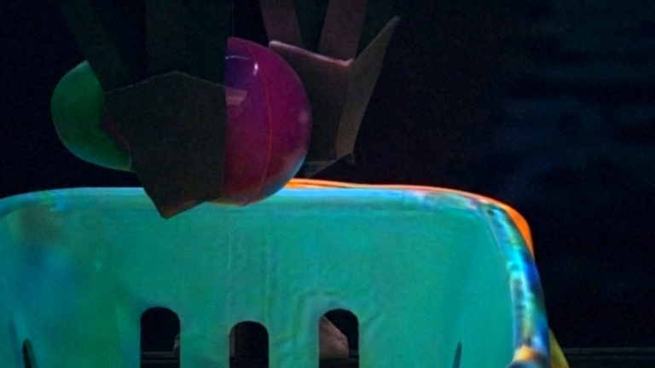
Give me the depth of pixel (x=550, y=367).
Answer:
48.3 cm
camera to pixel (x=46, y=205) distance pls
Answer:
66.1 cm
quick q: pixel (x=330, y=66) under 20 cm from the cam? Reply YES or NO.
Answer:
NO
How much distance separates the camera from pixel (x=58, y=94)?
Answer:
45.6 cm
Is pixel (x=67, y=196) nearer the camera than pixel (x=76, y=114) is? Reply YES or NO.
Answer:
NO
